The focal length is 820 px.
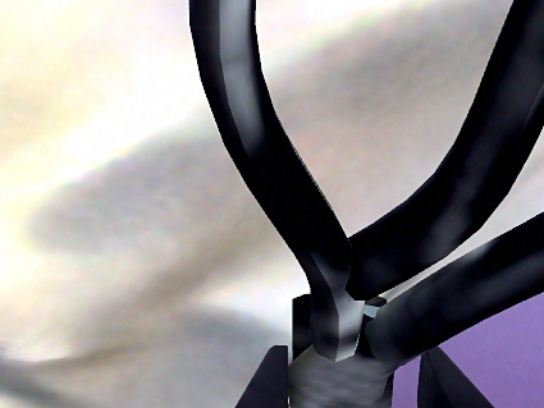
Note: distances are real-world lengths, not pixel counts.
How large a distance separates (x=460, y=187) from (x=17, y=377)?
194mm

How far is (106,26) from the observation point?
0.150m

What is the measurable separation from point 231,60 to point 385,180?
0.109 metres

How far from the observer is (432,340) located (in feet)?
0.407

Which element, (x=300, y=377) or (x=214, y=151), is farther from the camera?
(x=214, y=151)

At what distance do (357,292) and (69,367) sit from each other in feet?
0.514

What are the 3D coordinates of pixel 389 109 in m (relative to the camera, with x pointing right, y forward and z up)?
(0.025, 0.171, 0.020)

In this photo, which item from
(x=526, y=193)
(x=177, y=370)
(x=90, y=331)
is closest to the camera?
(x=526, y=193)

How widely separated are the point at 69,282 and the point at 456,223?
122 millimetres

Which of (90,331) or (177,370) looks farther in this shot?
(177,370)

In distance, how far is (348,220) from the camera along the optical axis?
0.672ft

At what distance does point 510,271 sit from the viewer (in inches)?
4.45

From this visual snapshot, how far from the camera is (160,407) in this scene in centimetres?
28.2

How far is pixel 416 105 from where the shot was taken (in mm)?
171

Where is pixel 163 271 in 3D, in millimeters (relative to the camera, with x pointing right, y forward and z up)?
(-27, 208, -17)

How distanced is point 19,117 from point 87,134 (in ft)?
0.044

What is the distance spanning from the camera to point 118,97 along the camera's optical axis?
0.535 feet

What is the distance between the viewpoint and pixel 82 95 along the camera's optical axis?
0.162 meters

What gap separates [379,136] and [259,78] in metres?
0.086

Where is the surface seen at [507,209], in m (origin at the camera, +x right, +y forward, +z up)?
(0.059, 0.203, -0.001)

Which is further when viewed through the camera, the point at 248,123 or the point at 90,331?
the point at 90,331

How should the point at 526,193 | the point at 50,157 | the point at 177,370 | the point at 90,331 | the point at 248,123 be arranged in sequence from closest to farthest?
the point at 248,123 → the point at 50,157 → the point at 526,193 → the point at 90,331 → the point at 177,370

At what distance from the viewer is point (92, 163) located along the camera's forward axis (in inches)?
6.92
